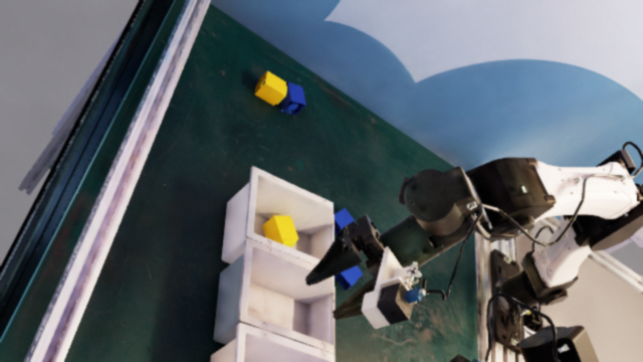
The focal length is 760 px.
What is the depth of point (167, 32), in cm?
121.2
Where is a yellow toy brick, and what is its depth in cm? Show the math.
Position in the image: (269, 86)
Edges: (264, 100), (278, 77)
Apparent size = sqrt((278 - 264)**2 + (100 - 77)**2) = 27 px
Physical size ~ 4.4 cm
Distance from the camera = focal length * physical size / apparent size = 760 * 4.4 / 27 = 123.9 cm
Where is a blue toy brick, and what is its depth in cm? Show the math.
Position in the image: (293, 94)
Edges: (289, 113), (299, 85)
Apparent size = sqrt((299 - 289)**2 + (113 - 85)**2) = 30 px
Physical size ~ 5.0 cm
Distance from the camera = focal length * physical size / apparent size = 760 * 5.0 / 30 = 126.7 cm
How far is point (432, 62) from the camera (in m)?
1.425
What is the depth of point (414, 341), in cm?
119.5
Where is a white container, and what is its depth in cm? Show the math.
Position in the image: (270, 302)
Edges: (219, 288), (334, 306)
Apparent size = sqrt((334 - 219)**2 + (306 - 288)**2) = 116 px
Physical size ~ 16.5 cm
Distance from the camera = focal length * physical size / apparent size = 760 * 16.5 / 116 = 108.1 cm
